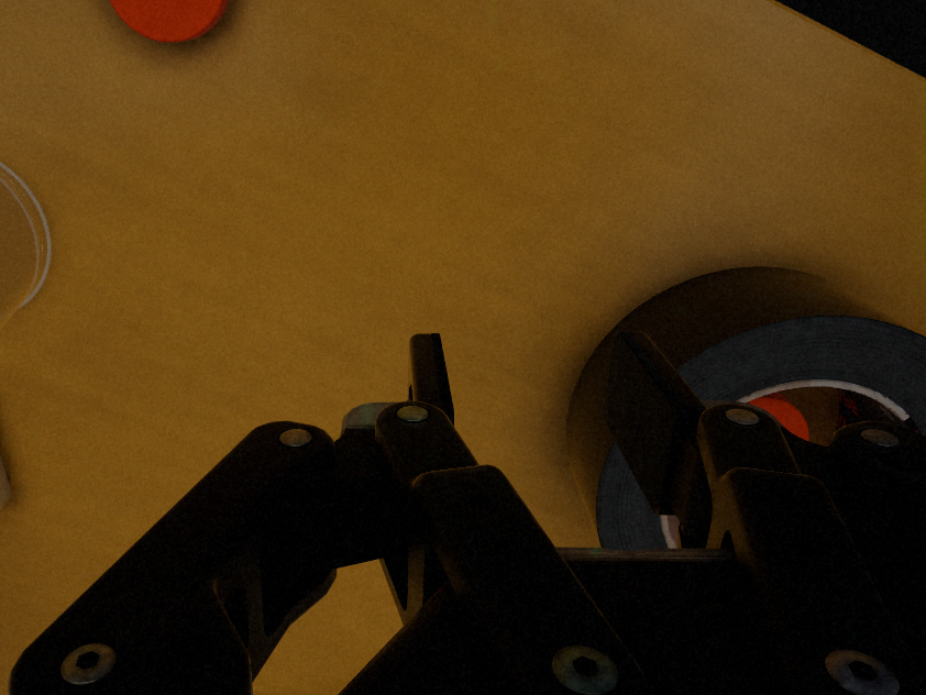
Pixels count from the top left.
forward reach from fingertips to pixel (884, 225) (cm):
9.6
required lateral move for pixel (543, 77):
right
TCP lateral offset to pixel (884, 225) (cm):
right by 13.3
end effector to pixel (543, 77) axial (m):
0.100
